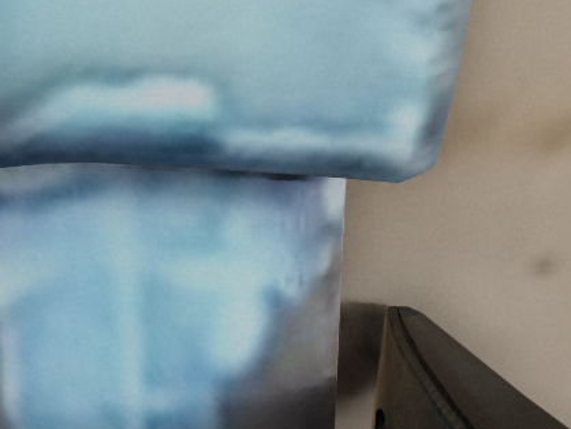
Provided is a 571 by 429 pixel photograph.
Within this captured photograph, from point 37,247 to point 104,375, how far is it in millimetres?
14

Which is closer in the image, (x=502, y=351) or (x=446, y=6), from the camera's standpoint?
(x=446, y=6)

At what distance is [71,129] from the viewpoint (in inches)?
2.43

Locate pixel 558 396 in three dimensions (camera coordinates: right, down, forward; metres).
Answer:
(0.036, 0.024, 0.113)

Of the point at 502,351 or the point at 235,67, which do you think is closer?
the point at 235,67

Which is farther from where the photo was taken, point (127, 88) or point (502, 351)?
point (502, 351)

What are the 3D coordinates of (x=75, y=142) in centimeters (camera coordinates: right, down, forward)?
(-1.6, -0.5, 6.2)

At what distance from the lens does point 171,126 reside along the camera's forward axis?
0.061m

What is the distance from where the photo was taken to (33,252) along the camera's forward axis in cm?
7.2

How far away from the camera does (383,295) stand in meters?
0.104

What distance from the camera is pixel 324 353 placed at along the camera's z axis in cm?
8.0

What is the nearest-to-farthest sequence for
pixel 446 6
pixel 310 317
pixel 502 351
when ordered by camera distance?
pixel 446 6 → pixel 310 317 → pixel 502 351

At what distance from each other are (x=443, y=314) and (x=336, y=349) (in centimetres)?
2.8

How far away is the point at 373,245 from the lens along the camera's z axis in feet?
0.328

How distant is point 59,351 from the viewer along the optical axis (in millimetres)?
77

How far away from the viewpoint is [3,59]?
2.36 inches

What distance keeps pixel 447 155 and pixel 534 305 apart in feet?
0.080

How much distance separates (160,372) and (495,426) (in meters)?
0.029

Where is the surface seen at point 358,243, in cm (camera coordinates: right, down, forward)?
(0.9, 0.3, 10.0)

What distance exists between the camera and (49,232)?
7.1 cm

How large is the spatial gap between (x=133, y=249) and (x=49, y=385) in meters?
0.018

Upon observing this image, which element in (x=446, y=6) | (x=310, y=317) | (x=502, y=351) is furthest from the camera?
(x=502, y=351)
